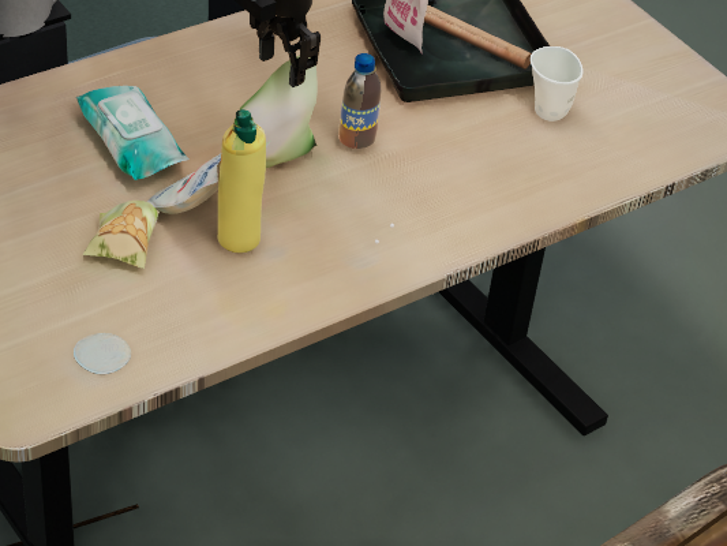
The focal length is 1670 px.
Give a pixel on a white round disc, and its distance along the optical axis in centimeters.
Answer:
(116, 351), 223.5 centimeters

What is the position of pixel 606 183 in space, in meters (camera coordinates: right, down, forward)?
(0.375, -0.138, 2.577)

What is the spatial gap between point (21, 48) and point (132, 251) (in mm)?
571

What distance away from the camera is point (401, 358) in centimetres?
326.9

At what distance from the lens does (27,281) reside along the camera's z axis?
2319mm

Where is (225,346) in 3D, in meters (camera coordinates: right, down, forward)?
(-0.187, 0.099, 2.261)

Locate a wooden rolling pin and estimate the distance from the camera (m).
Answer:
(443, 25), 2.808 m

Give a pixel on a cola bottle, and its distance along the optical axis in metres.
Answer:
(352, 135), 2.558 metres

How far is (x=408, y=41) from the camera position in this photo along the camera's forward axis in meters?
2.796

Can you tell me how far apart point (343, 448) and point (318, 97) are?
73.5cm

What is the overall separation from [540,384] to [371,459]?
0.376 m

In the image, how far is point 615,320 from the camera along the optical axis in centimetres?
339.5

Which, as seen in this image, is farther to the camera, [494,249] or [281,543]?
[281,543]

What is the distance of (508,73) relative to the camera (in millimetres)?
2755

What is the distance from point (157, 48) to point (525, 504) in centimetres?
105.2

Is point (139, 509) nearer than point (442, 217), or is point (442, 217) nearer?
point (442, 217)

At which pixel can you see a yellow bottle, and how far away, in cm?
(248, 179), 230.1 cm

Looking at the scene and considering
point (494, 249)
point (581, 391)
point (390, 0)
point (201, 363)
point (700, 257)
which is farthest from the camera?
point (700, 257)

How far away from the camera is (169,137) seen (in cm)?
250.0

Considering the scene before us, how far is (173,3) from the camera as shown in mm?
4070

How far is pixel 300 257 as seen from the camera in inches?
94.50

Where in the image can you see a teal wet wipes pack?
(128, 112)

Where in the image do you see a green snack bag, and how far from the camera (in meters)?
[122, 239], 2.347 meters
